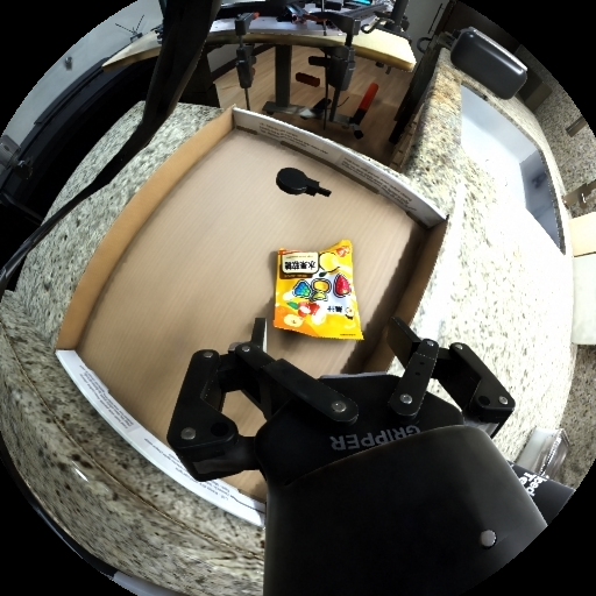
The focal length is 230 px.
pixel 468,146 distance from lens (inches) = 19.9
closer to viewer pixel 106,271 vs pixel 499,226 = pixel 106,271
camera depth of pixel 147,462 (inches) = 6.8
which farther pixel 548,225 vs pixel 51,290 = pixel 548,225
